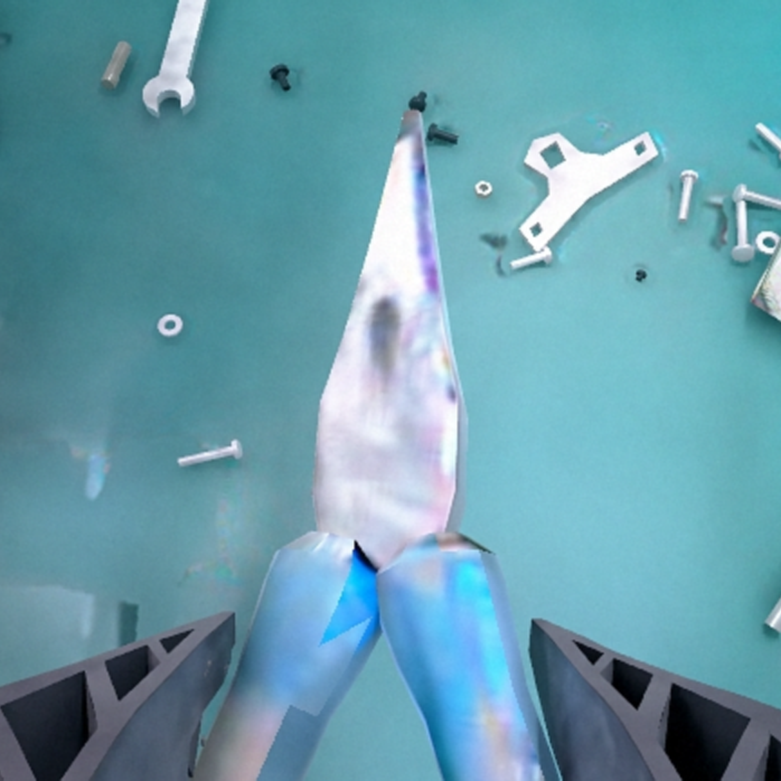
What is the remaining forward travel for the fingers to reach the silver open end wrench near column 188, row 15? Measure in inches. 9.7
How far left or right, up or down, and forward or back must the fingertips move to reach the silver metal bracket near column 564, row 181? Measure in inches. Count right and down and forward as positive. 2.2, -2.1, 8.0
Determine the lateral and vertical displacement of the end effector required to align it with the silver open end wrench near column 188, row 15 in the end effector's frame. Measure in inches. Use signs: + is right and down. -2.9, -4.3
